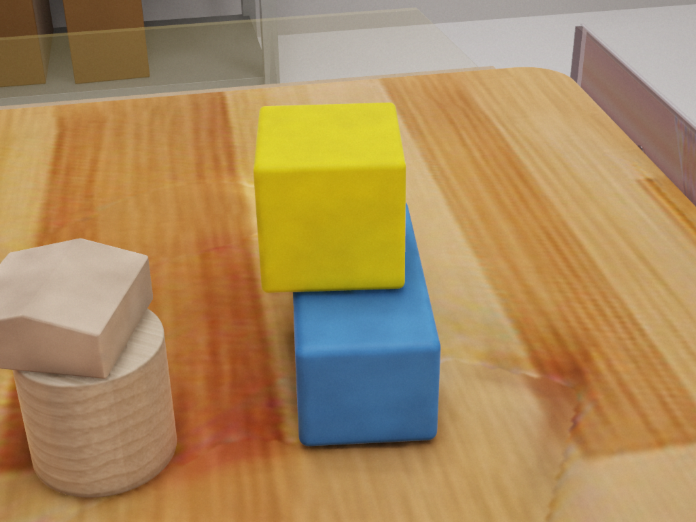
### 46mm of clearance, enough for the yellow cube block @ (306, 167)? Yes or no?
yes

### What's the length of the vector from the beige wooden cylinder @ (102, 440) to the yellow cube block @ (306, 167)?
Roughly 68mm.

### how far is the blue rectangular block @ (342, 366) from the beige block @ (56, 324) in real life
About 57mm apart.

